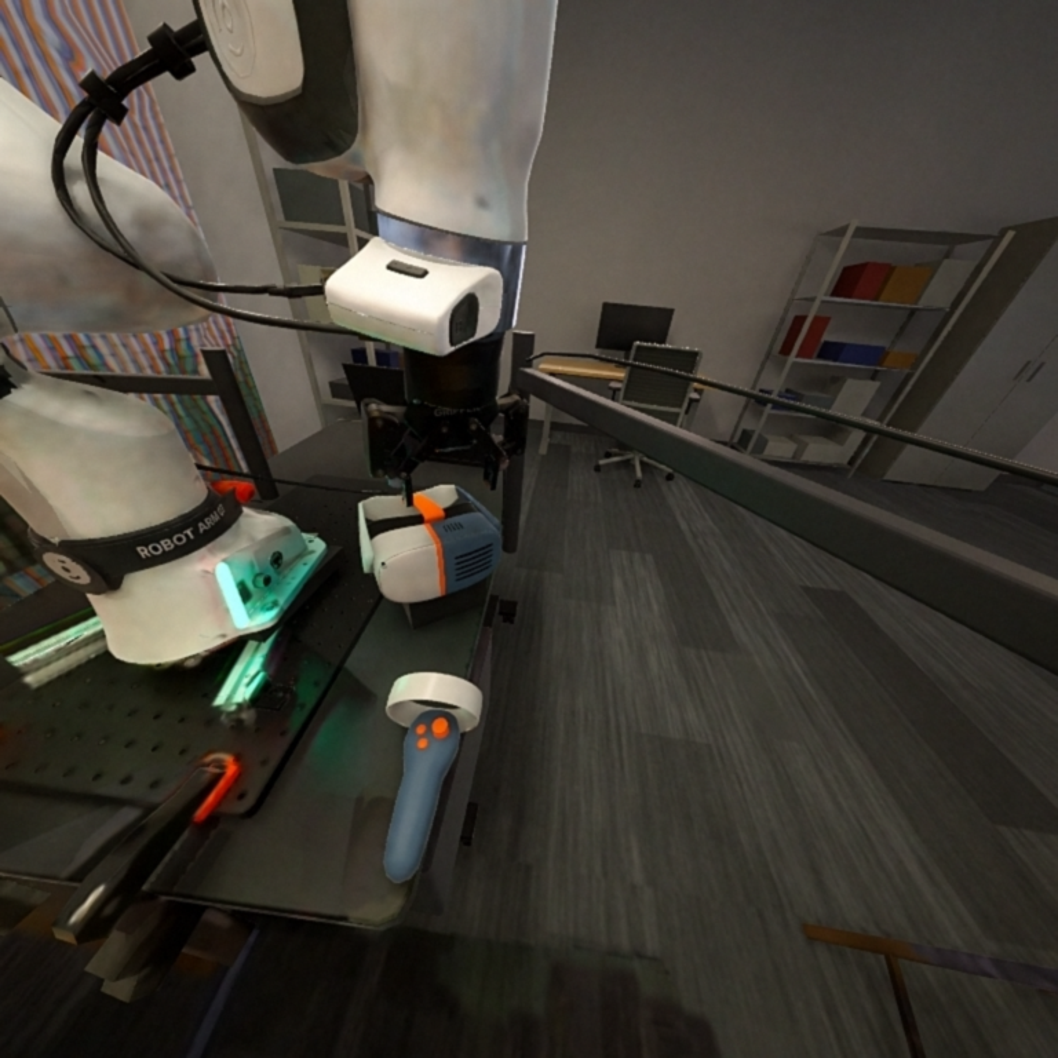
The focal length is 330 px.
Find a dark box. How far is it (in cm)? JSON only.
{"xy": [466, 598], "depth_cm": 47.5}
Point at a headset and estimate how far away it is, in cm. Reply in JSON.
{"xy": [440, 539], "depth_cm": 39.1}
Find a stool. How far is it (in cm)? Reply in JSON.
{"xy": [1038, 978], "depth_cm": 48.4}
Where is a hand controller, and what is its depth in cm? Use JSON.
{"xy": [438, 750], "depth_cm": 30.6}
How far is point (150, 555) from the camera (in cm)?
28.7
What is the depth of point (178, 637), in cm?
32.9
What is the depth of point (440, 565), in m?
0.399
